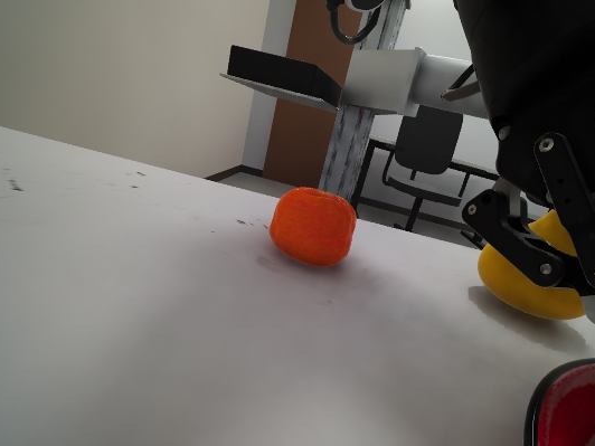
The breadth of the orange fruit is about 5.6 centimetres.
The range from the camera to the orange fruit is 19.1 centimetres.
